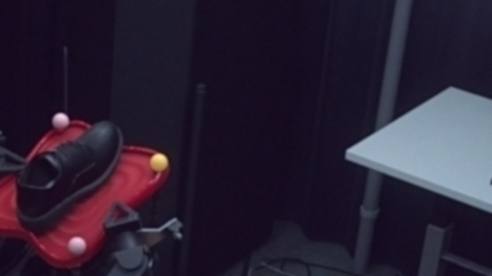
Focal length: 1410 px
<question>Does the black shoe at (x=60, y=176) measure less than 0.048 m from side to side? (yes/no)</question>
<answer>No</answer>
